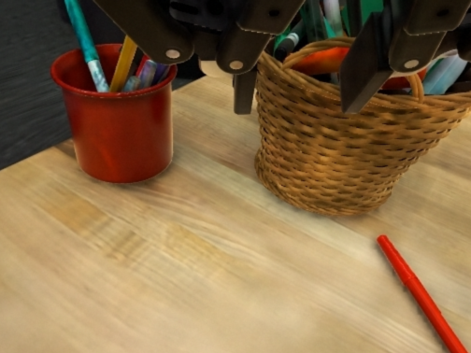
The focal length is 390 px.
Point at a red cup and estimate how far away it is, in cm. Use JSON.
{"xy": [140, 132], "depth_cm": 28.6}
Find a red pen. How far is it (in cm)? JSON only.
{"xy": [452, 343], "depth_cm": 22.2}
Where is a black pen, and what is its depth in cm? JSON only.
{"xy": [299, 32], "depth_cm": 26.7}
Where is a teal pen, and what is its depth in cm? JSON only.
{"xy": [74, 5], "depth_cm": 29.7}
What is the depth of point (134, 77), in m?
0.27
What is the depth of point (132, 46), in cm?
22.8
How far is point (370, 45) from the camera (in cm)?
13.3
